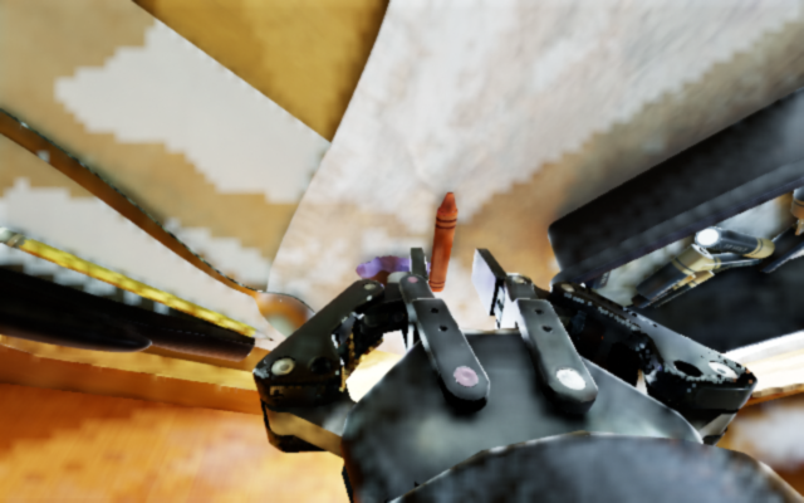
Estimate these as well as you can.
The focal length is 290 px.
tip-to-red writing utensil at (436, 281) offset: left by 2 mm, down by 26 mm and forward by 27 mm
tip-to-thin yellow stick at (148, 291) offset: left by 203 mm, down by 31 mm and forward by 23 mm
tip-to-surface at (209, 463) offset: left by 233 mm, down by 256 mm and forward by 44 mm
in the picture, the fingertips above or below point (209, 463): above
